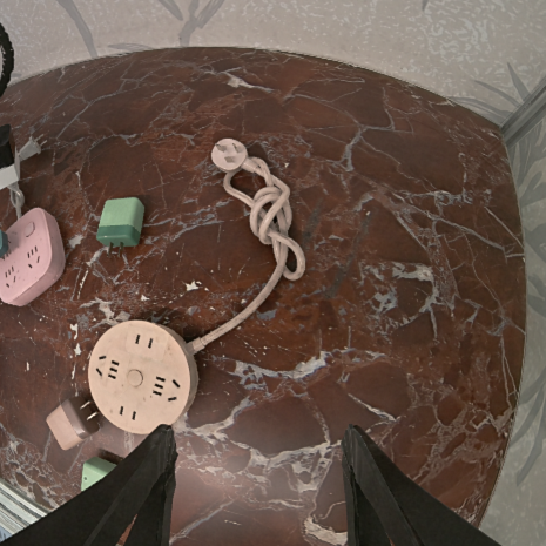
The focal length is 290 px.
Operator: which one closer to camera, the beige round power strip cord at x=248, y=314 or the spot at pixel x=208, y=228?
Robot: the beige round power strip cord at x=248, y=314
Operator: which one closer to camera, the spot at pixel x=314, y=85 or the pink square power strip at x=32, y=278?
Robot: the pink square power strip at x=32, y=278
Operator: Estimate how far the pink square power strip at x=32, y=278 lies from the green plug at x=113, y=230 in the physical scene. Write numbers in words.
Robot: eleven centimetres
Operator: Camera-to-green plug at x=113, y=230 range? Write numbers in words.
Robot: twenty-five centimetres
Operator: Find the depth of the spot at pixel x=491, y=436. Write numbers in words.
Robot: twenty-three centimetres
